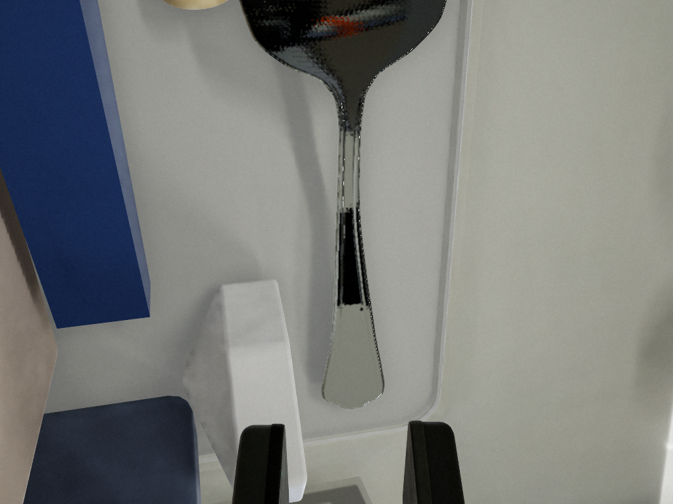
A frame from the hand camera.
Question: What is the depth value of the spot at (4, 65)? In cm, please. Reply in plain English.
Answer: Looks like 15.1 centimeters.

Question: What's the camera-distance offset of the spot at (124, 458) beyond the spatula at (354, 48)? In cm, please. Reply in plain English.
Answer: About 4.8 centimeters further away.

Question: Estimate the camera's range to the spot at (362, 322). In cm, please. Reply in plain English.
Answer: The spot at (362, 322) sits about 23.0 centimeters away.

Question: Given the spot at (185, 368) and the spot at (75, 285), return the one closer to the camera. Reply in plain English.
Answer: The spot at (75, 285).

Question: Along the viewing direction, how far away is the spot at (291, 482)? In cm, please. Reply in plain English.
Answer: Around 19.2 centimeters.

